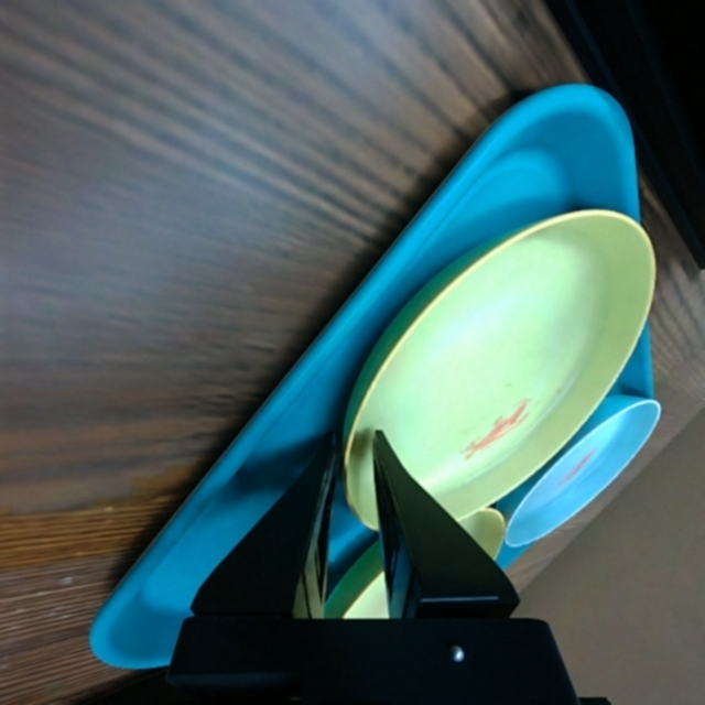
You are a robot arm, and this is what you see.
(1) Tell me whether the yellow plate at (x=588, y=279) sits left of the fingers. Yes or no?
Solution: No.
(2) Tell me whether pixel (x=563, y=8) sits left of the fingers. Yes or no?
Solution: No.
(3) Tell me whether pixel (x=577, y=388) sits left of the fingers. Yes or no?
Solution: No.
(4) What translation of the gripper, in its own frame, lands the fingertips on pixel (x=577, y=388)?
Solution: Right by 150 millimetres, down by 19 millimetres, forward by 59 millimetres.
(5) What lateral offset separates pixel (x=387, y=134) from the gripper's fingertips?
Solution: Right by 9 millimetres.
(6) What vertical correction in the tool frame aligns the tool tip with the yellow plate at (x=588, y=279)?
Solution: Up by 58 millimetres.
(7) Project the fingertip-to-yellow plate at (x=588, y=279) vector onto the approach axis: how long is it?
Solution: Roughly 54 millimetres.
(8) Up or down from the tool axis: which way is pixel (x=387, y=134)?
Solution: Up.
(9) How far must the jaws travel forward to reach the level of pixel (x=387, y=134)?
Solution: Roughly 12 millimetres.
